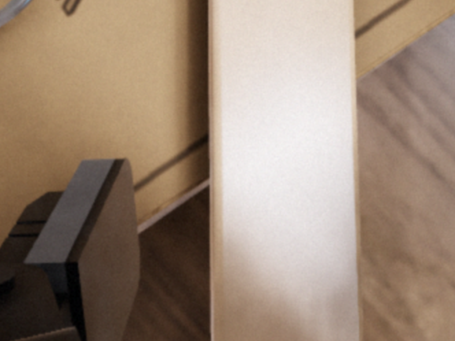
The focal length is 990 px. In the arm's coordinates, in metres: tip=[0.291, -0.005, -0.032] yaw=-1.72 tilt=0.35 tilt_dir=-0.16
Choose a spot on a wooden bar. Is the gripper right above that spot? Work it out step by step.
Wooden bar: pixel (269, 137)
Spot straight below the gripper: (299, 203)
Offset right in the image ≈ -0.005 m
Offset up in the image ≈ 0.012 m
Image right, in the arm's axes = (cos(yaw), sin(yaw)) = (cos(-1.72), sin(-1.72)) = (-0.149, -0.989)
Image up, in the arm's axes = (-sin(yaw), cos(yaw)) = (0.989, -0.149)
Move = offset right * image right + offset up * image up = -0.005 * (-0.149, -0.989) + 0.012 * (0.989, -0.149) = (0.013, 0.003) m
Goal = tip + move = (0.291, -0.005) + (0.013, 0.003) = (0.304, -0.002) m
Distance to move = sqrt(0.013^2 + 0.003^2) = 0.013 m
Lined up (within 0.02 m)? 0.013 < 0.02, so yes
